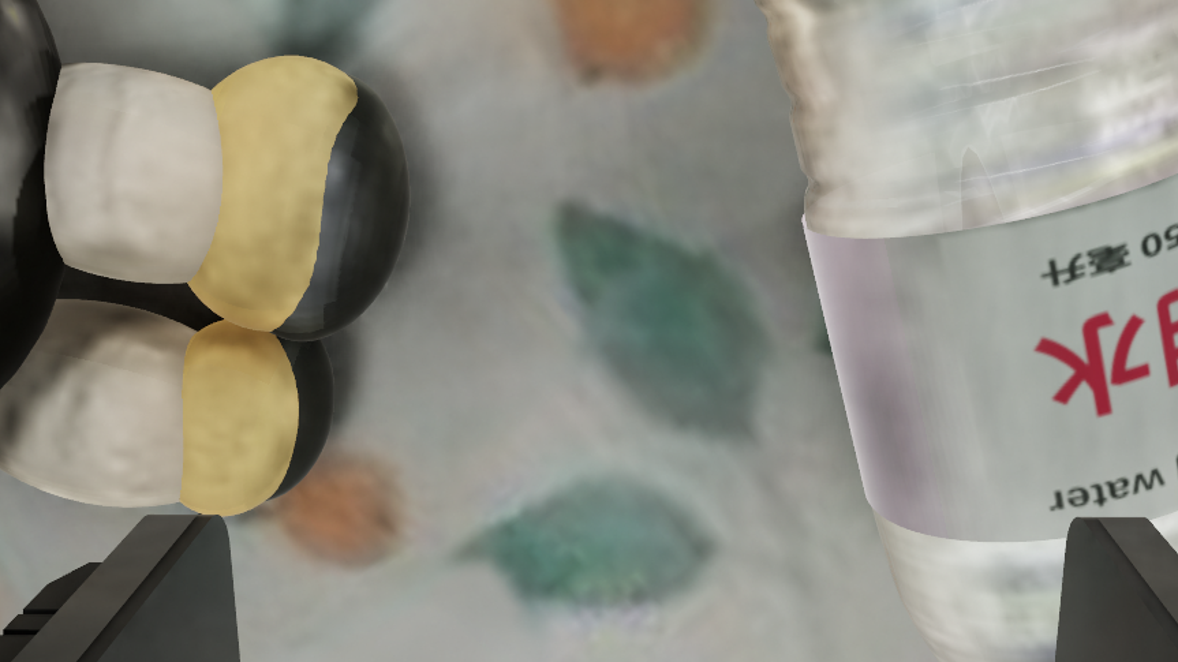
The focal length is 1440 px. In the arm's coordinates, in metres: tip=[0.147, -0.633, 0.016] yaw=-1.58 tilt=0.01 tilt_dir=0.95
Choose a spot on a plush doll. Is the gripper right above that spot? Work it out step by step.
Plush doll: at (277, 225)
Going straight down, the gripper lands at: (659, 354)
Error right in the picture ≈ -0.052 m
Error up in the picture ≈ 0.028 m
Picture right, in the arm's axes = (cos(yaw), sin(yaw)) = (cos(-1.58), sin(-1.58)) = (-0.009, -1.000)
Picture up, in the arm's axes = (-sin(yaw), cos(yaw)) = (1.000, -0.009)
Move = error right × picture right + error up × picture up = -0.052 × (-0.009, -1.000) + 0.028 × (1.000, -0.009) = (0.028, 0.052) m
New position = tip + move = (0.147, -0.633) + (0.028, 0.052) = (0.175, -0.581) m
Distance to move = √(0.028² + 0.052²) = 0.059 m
Lined up (within 0.02 m)? 0.059 ≥ 0.02, so no
